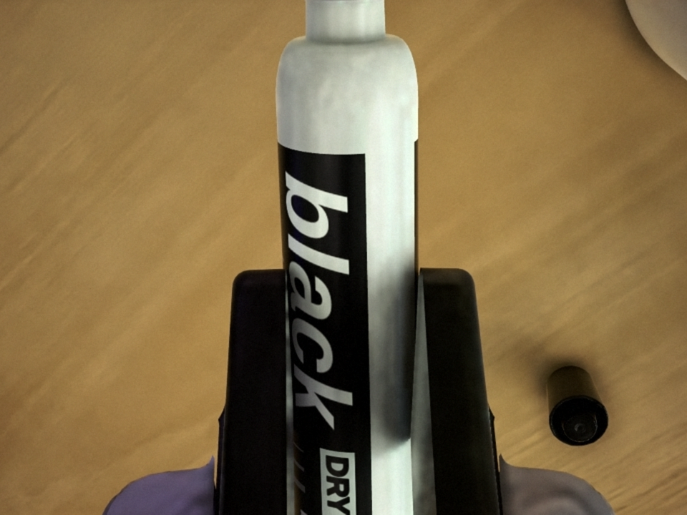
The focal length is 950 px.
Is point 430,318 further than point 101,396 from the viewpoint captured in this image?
No

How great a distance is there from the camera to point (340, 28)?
0.105 m

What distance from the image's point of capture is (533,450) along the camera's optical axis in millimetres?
330

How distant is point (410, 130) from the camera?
0.109m

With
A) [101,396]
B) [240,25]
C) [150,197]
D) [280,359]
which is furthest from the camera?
[101,396]

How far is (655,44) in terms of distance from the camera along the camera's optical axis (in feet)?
0.826

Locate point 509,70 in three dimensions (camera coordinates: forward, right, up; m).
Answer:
(0.283, 0.050, 0.056)

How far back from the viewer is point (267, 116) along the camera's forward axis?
0.295m

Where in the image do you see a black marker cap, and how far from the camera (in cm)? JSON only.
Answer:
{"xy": [575, 406], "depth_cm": 29.7}

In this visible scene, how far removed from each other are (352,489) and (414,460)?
1.1 cm

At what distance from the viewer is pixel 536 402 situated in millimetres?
323

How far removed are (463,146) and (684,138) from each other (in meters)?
0.066

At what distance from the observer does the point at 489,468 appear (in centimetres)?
9.4

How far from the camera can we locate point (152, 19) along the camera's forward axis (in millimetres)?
287

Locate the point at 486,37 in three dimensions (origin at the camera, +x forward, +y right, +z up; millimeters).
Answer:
(280, 42, 65)

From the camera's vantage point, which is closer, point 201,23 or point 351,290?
point 351,290

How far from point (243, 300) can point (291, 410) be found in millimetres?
16
